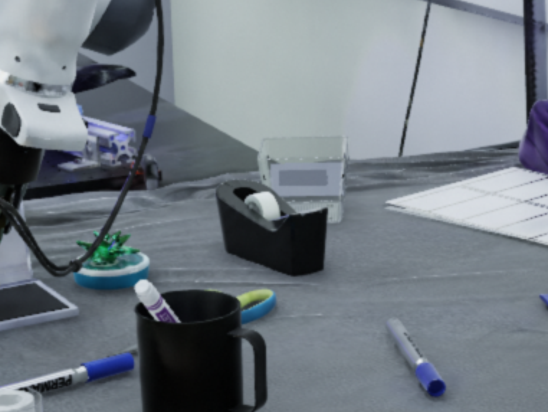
Measured in 3D, the distance from point [108, 103] to the black cup located at [177, 402] is 1.31 meters.
Of point [455, 203] and point [305, 343], the shallower in depth is point [305, 343].
Measured from the camera, point [108, 103] is 2.58 meters away.
Seen from the camera, the black tape dispenser located at [248, 213] lies at a depth of 1.79 meters.
Between point [400, 224] and the black cup located at [177, 402], the one lying at greater depth is point [400, 224].
